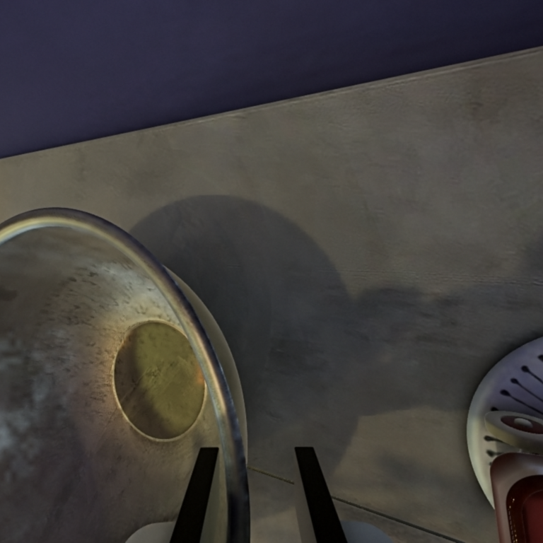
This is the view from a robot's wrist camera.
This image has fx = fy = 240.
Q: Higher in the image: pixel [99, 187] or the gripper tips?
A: pixel [99, 187]
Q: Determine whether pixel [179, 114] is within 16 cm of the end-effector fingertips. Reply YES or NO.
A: NO
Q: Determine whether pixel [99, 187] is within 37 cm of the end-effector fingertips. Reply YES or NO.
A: YES
